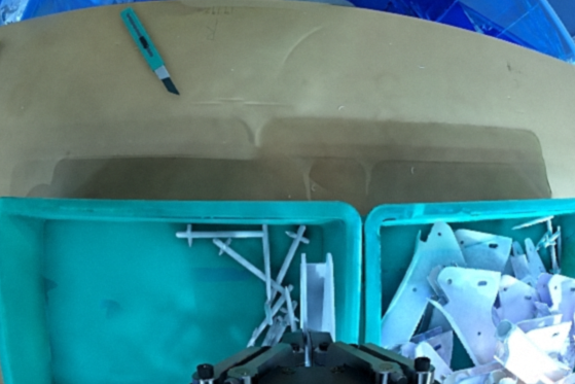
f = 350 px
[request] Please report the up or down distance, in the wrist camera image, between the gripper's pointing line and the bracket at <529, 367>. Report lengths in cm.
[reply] Down 6.2 cm
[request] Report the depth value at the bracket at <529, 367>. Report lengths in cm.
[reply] ~23.7 cm
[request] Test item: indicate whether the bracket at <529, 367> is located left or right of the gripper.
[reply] Right
